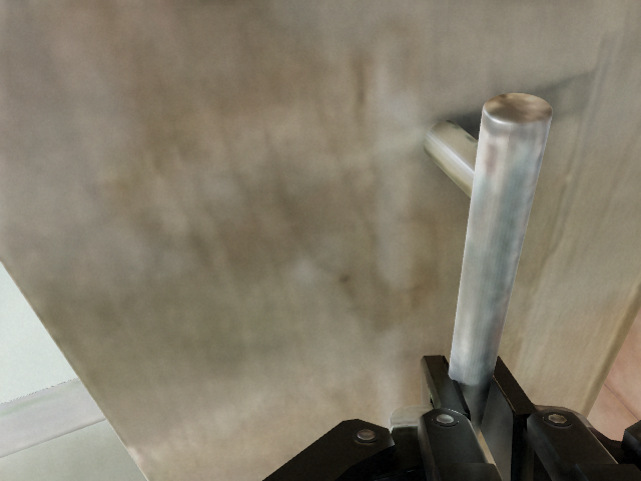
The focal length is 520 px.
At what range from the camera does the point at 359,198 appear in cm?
12.3

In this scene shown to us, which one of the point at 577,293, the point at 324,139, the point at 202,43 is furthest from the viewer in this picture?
the point at 577,293

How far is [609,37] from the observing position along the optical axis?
0.120m

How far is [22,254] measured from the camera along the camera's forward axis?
0.102 meters

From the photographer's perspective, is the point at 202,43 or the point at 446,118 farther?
the point at 446,118

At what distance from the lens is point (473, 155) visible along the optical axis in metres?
0.107

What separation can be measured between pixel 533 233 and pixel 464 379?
0.162 feet

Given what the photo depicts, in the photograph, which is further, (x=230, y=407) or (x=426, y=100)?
(x=230, y=407)

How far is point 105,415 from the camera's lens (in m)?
0.139

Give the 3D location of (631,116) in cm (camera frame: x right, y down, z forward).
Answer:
(8.2, -3.3, 13.9)

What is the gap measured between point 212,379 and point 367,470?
0.187 ft

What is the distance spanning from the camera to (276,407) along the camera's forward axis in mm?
164

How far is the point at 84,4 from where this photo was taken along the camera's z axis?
80 mm

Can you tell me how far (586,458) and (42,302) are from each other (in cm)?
11.4

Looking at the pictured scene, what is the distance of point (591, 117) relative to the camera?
134 millimetres

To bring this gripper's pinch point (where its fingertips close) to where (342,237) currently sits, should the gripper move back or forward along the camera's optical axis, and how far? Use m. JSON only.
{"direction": "back", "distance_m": 0.032}

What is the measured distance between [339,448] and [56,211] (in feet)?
0.238

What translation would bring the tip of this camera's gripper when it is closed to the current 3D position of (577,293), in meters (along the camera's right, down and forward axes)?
(0.048, -0.026, 0.024)

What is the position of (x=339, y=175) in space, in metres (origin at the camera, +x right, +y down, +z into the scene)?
(0.004, -0.014, 0.117)

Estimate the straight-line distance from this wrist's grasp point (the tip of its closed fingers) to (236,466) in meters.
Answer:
0.080

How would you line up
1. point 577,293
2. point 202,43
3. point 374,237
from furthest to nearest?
point 577,293
point 374,237
point 202,43

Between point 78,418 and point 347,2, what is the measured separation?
769 mm

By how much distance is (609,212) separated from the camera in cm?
16.2

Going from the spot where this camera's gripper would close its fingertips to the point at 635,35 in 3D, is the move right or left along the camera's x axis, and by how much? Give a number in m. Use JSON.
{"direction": "right", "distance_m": 0.031}

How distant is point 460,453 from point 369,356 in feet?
0.205

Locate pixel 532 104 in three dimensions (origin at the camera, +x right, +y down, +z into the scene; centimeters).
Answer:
(3.7, -2.4, 9.2)
